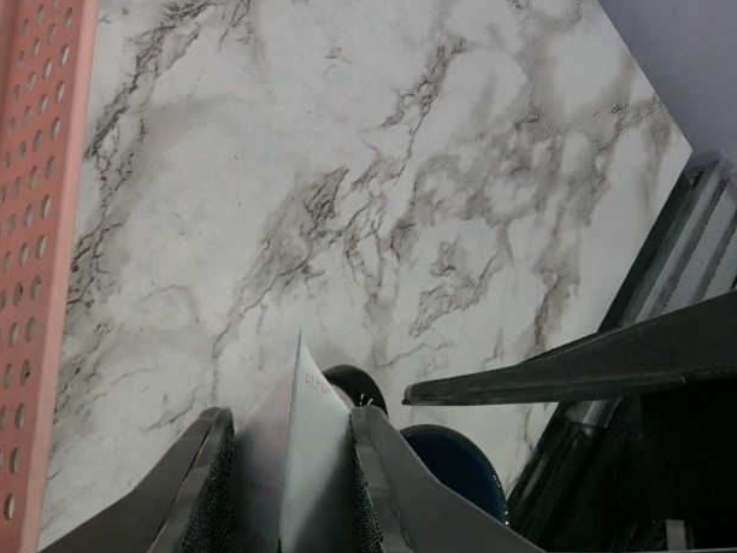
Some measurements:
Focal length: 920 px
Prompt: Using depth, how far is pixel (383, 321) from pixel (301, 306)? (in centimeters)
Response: About 5.5 cm.

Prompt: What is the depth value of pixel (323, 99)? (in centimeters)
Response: About 51.0 cm.

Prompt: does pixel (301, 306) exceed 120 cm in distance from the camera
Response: No.

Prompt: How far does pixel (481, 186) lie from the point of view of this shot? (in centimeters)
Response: About 57.7 cm.

